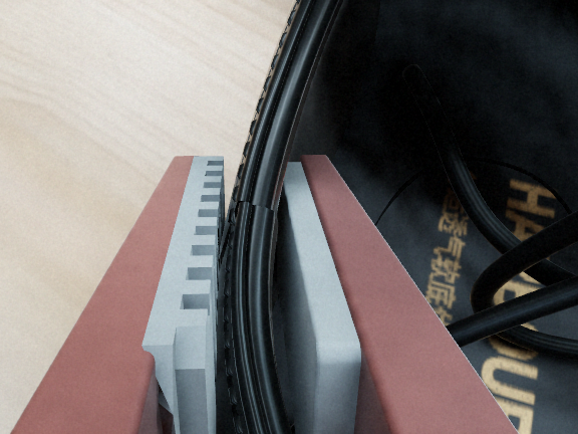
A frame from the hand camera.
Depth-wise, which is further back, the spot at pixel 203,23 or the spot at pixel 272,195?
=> the spot at pixel 203,23
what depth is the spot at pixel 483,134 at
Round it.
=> 11 cm
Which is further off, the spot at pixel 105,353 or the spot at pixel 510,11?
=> the spot at pixel 510,11
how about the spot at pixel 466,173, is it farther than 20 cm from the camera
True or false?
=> false
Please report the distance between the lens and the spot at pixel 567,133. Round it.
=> 11 cm
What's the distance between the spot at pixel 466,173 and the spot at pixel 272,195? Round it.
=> 5 cm
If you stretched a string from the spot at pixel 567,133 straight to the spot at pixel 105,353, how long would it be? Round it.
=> 11 cm
